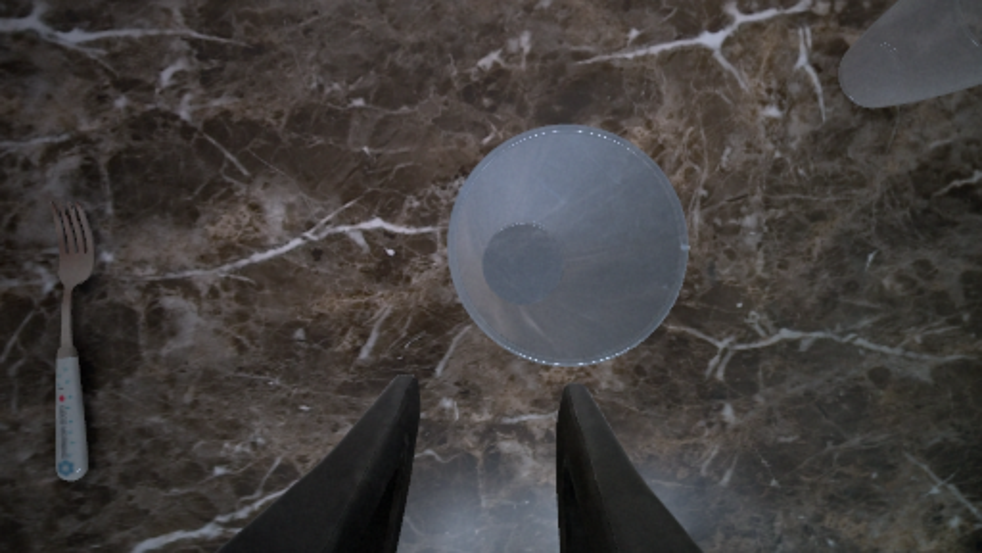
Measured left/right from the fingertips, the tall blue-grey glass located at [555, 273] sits 3.6 centimetres to the right.
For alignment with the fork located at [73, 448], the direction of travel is left.
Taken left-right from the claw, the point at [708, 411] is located 14.8 centimetres to the right.
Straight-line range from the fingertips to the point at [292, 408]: 22.1 centimetres.
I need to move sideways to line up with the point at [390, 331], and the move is 7.7 centimetres to the left.
